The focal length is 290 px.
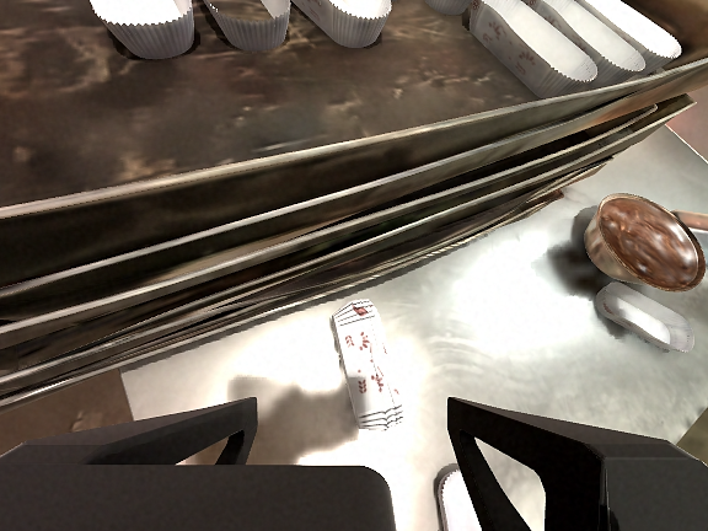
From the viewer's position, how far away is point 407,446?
35.4 centimetres

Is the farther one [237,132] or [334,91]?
[334,91]

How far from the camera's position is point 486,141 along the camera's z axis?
0.22 meters

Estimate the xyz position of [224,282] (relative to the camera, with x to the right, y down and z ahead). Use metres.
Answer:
(-0.127, 0.016, 0.282)

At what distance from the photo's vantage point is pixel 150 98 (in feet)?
0.68

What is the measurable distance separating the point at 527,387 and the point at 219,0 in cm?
57.0

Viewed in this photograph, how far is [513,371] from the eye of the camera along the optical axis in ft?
1.34

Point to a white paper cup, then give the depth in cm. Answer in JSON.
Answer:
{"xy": [618, 296], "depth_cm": 48.4}

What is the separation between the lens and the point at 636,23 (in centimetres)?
35.5

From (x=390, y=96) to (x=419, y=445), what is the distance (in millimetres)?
386

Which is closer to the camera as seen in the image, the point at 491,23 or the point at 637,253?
the point at 491,23

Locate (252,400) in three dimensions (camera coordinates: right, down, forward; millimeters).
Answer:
(-41, 55, 118)

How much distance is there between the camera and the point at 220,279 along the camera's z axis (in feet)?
0.93

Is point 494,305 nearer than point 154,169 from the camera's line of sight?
No

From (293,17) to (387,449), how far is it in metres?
0.47

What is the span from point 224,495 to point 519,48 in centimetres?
37.7

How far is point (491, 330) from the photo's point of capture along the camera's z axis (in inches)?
16.88

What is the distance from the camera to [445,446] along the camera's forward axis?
360 mm
